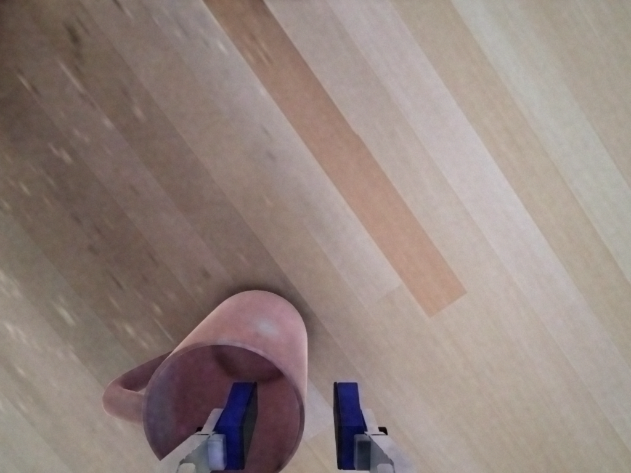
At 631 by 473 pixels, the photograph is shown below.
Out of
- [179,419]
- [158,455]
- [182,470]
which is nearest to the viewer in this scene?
[182,470]

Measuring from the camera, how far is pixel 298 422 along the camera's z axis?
0.173m

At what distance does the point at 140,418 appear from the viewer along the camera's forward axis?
165 millimetres

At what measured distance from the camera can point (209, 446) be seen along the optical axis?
0.135 meters

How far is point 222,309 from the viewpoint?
20.9cm

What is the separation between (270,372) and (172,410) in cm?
8.4

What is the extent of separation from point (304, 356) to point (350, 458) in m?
0.069

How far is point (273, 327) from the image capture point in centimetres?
18.9

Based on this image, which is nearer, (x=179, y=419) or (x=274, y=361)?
(x=274, y=361)

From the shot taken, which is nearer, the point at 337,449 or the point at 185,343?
the point at 337,449

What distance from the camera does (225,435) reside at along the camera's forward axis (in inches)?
5.41

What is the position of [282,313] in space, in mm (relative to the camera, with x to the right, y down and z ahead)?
(-21, 50, 217)

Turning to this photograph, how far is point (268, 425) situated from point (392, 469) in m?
0.110

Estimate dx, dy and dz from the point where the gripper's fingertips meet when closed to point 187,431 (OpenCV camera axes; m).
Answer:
(-0.062, 0.027, 0.016)

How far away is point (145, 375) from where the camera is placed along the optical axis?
0.679 feet

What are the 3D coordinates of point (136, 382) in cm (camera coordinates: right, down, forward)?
(-10.7, 8.7, 20.2)

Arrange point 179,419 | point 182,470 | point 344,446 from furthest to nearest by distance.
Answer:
point 179,419 → point 344,446 → point 182,470

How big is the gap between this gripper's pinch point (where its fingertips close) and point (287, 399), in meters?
0.053

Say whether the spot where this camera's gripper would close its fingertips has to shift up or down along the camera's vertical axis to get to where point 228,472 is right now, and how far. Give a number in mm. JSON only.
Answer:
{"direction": "down", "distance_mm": 41}

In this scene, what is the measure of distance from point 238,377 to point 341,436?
139 millimetres

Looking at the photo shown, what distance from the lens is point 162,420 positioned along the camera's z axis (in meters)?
0.177

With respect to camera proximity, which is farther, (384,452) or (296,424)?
(296,424)

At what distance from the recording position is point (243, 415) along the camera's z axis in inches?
5.73

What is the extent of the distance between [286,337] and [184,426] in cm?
7.7

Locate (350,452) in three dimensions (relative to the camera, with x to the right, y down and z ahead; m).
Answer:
(0.015, 0.090, 0.141)

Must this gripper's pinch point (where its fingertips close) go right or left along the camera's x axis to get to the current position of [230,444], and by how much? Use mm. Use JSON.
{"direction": "left", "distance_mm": 25}
